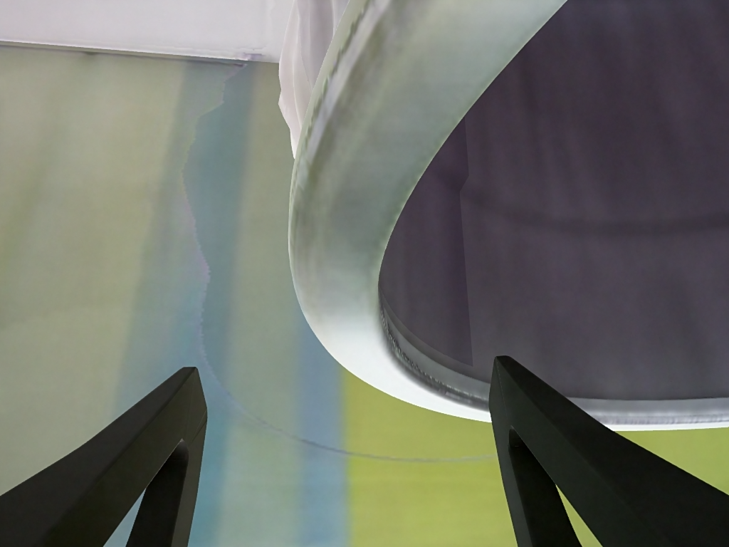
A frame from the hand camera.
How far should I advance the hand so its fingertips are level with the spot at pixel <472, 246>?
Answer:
8.9 centimeters.
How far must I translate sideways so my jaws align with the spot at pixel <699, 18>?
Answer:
17.4 centimeters right.
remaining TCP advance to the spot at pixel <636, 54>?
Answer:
19.7 centimeters.
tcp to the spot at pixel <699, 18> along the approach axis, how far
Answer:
20.1 centimeters.
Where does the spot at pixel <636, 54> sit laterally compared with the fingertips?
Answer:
14.5 centimeters right.
